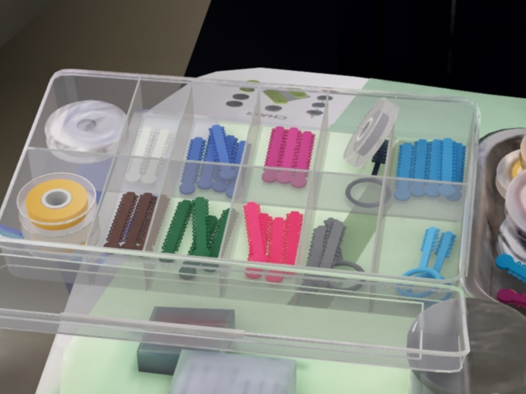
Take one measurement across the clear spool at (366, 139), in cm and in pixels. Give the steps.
True span ≈ 4.9 cm
Edges: (350, 164), (391, 102)
Apparent span = √((391 − 350)² + (164 − 102)²) = 74 px
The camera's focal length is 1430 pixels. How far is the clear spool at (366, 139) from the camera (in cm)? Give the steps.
Distance from the camera = focal length × true span ÷ apparent span = 1430 × 4.9 ÷ 74 = 94.7 cm
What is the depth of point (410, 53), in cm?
185.5
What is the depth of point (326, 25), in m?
2.11
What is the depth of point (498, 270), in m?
0.88
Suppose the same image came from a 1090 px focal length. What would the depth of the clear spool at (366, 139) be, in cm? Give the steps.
Distance from the camera = focal length × true span ÷ apparent span = 1090 × 4.9 ÷ 74 = 72.2 cm
